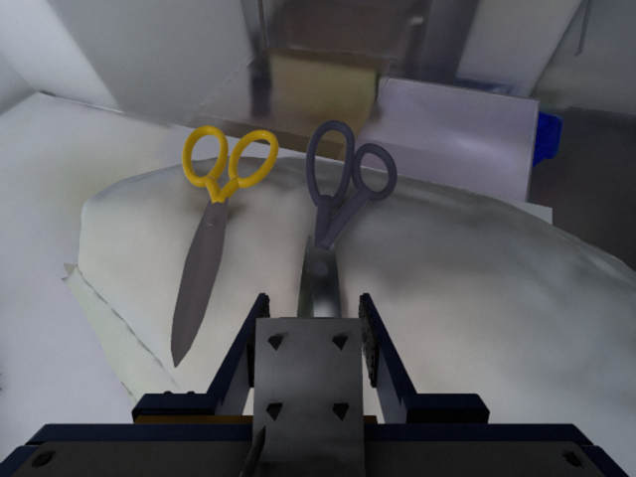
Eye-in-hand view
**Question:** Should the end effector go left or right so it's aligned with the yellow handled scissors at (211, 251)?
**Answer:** Left

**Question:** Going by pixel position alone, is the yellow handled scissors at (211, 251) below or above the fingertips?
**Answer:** Above

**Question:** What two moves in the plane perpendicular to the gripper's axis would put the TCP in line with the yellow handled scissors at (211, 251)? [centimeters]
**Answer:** Left 8.0 centimeters, then up 2.5 centimeters

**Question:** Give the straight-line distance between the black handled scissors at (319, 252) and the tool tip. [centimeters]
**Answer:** 5.2 centimeters

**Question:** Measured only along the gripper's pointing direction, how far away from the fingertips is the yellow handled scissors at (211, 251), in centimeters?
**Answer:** 4.6 centimeters

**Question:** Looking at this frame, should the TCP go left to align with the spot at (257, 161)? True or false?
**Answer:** True

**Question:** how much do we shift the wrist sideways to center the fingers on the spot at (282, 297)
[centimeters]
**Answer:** Left 2.5 centimeters

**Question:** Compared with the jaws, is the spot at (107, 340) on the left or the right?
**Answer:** Left

